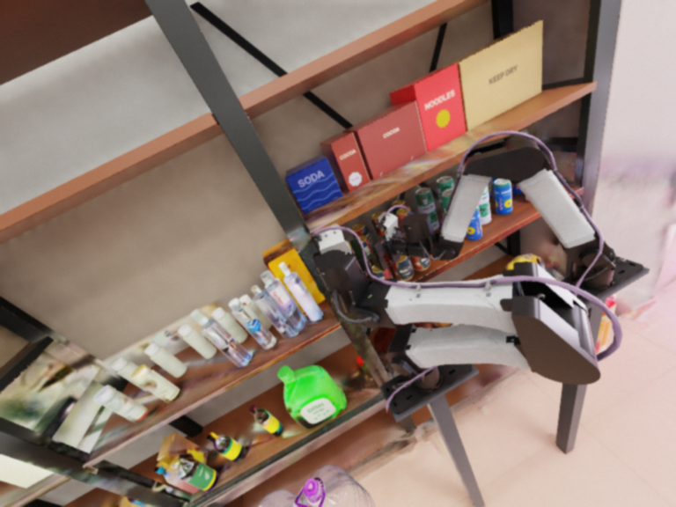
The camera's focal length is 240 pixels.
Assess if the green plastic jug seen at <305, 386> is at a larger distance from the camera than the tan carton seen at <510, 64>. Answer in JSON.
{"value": true}
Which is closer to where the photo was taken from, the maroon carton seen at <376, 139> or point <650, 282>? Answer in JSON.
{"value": "maroon carton seen at <376, 139>"}
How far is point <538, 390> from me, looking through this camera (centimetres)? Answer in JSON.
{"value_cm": 128.1}
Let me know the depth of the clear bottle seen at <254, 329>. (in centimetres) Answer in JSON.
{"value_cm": 81.7}
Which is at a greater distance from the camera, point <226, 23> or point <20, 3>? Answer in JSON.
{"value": "point <226, 23>"}
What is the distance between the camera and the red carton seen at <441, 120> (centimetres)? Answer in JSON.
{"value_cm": 77.3}
